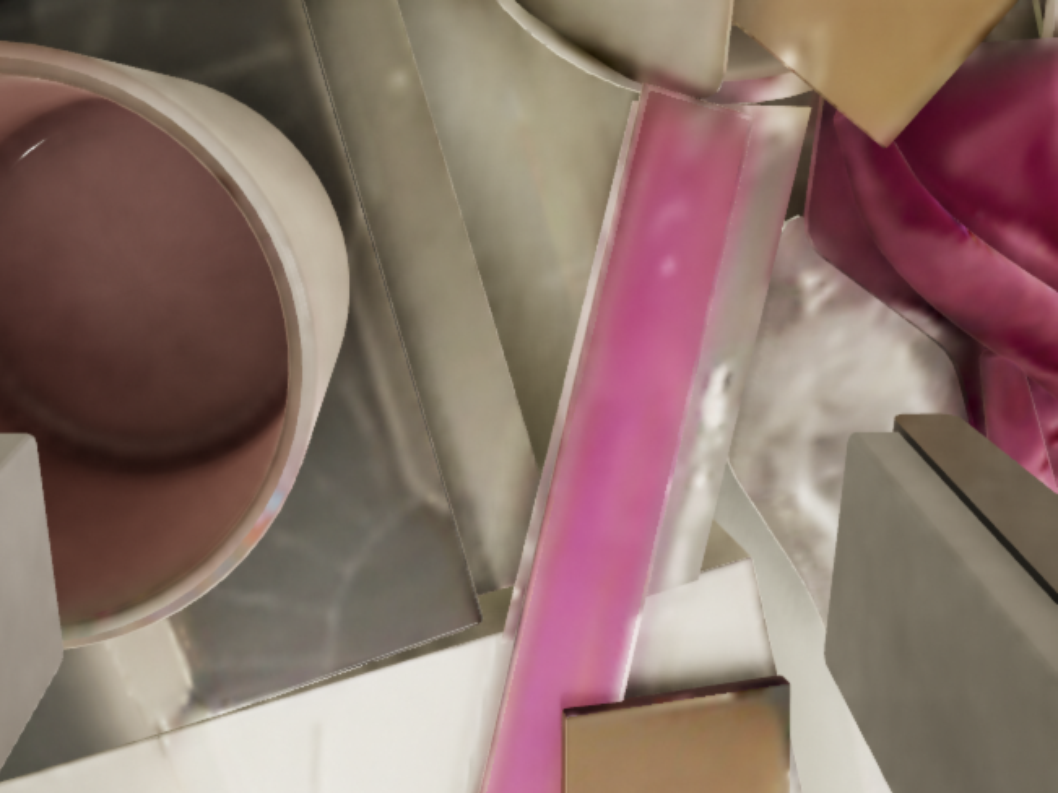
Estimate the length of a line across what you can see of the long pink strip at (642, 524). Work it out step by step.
Actual span ≈ 3.8 cm
Opposite edges: (535, 498), (706, 540)
Apparent span = √((706 - 535)² + (540 - 498)²) = 176 px
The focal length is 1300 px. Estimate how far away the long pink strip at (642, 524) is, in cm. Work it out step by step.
Depth = focal length · actual span / apparent span = 1300 · 3.8 / 176 = 28.1 cm
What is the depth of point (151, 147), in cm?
25.0
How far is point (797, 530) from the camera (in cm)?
30.4
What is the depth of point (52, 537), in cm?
21.9
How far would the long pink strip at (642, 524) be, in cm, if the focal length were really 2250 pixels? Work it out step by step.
Depth = focal length · actual span / apparent span = 2250 · 3.8 / 176 = 48.6 cm
